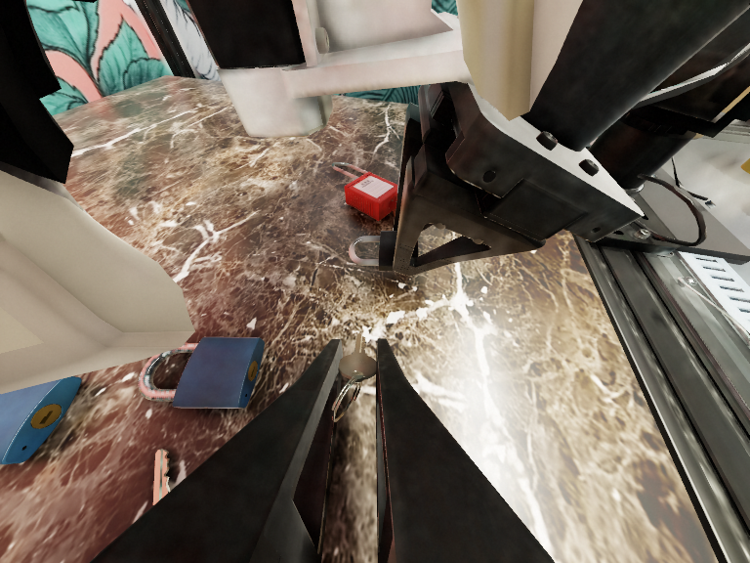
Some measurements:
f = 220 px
The approach-axis offset between the TCP and the blue padlock at pixel 217,363 is one centimetre.
In the camera picture, the vertical way to aim at the red padlock at pixel 369,189 is up.
The lateral shift required before the jaws line up with the blue padlock at pixel 217,363 is eight centimetres left.
The fingertips would come level with the red padlock at pixel 369,189 after a forward move of sixteen centimetres.
From the lens, the black padlock at pixel 386,238 is about sixteen centimetres away.
The side of the gripper that the black padlock at pixel 386,238 is on is the right.
